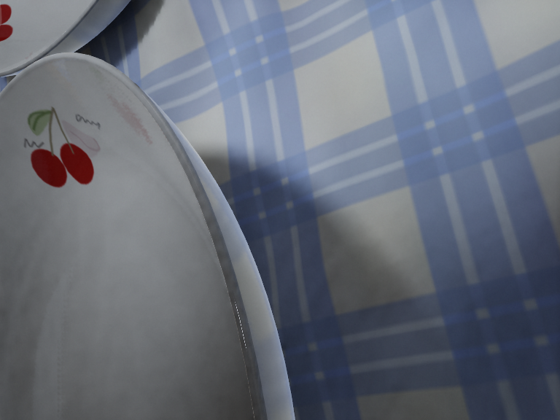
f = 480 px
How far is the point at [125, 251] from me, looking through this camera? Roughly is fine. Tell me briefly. 5 inches from the camera.
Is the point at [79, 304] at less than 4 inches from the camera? no
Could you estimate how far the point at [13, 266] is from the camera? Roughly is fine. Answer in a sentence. Its depth is about 7 inches.
